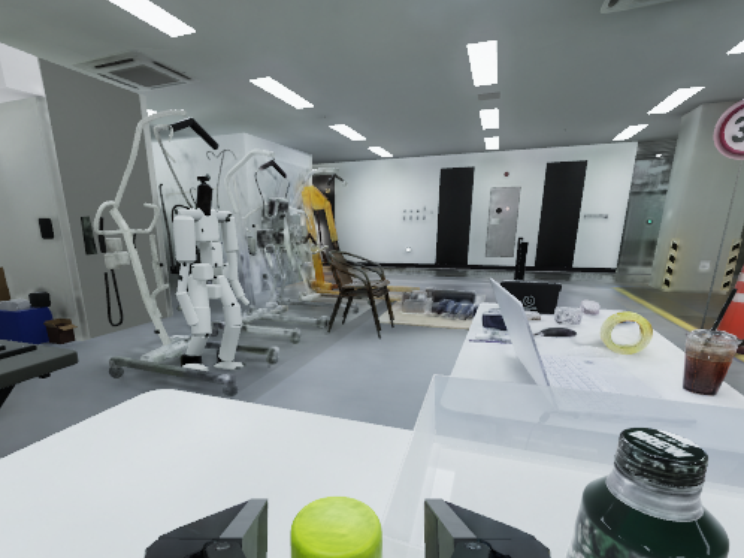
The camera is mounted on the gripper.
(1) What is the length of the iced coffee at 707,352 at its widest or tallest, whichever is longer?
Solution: 14.1 cm
